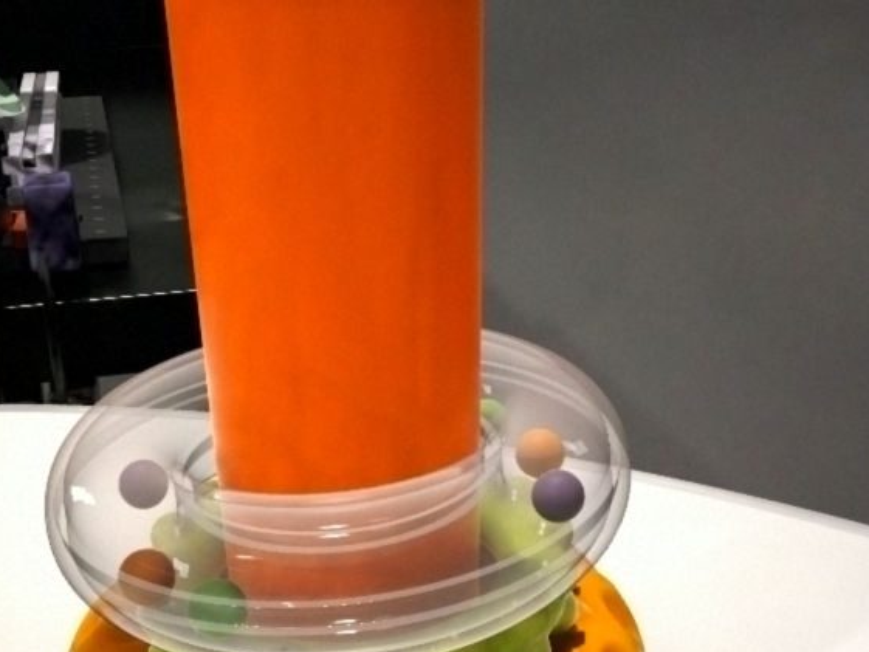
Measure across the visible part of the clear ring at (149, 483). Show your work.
Actual span ≈ 7.6 cm
Edges: (44, 524), (630, 485)
Apparent span = √((630 - 44)² + (524 - 485)²) = 587 px
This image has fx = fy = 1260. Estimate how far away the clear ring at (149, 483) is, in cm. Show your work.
Distance = focal length · actual span / apparent span = 1260 · 7.6 / 587 = 16.3 cm
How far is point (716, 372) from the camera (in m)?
1.61
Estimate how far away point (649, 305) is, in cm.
163.2
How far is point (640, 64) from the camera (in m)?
1.54
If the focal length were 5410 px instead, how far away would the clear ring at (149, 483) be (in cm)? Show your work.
Distance = focal length · actual span / apparent span = 5410 · 7.6 / 587 = 70.0 cm
